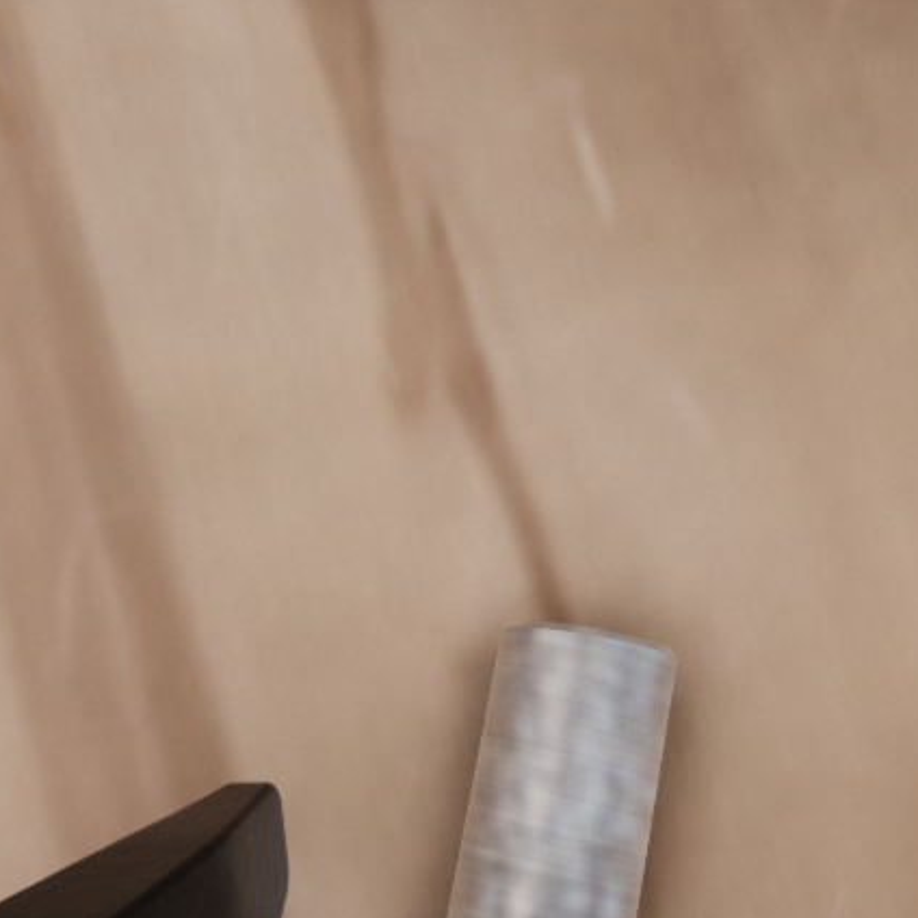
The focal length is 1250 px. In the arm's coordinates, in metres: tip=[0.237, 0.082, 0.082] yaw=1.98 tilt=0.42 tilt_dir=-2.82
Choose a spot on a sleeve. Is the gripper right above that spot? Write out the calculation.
Sleeve: pixel (538, 886)
Spot straight below the gripper: (710, 778)
Gap right in the image ≈ -0.021 m
Gap up in the image ≈ -0.008 m
Image right, in the arm's axes = (cos(yaw), sin(yaw)) = (cos(1.98), sin(1.98)) = (-0.398, 0.917)
Image up, in the arm's axes = (-sin(yaw), cos(yaw)) = (-0.917, -0.398)
Move = gap right * image right + gap up * image up = -0.021 * (-0.398, 0.917) + (-0.008) * (-0.917, -0.398) = (0.016, -0.016) m
Goal = tip + move = (0.237, 0.082) + (0.016, -0.016) = (0.253, 0.066) m
Distance to move = sqrt(0.016^2 + (-0.016)^2) = 0.023 m
Lined up (within 0.02 m)? 0.023 >= 0.02, so no
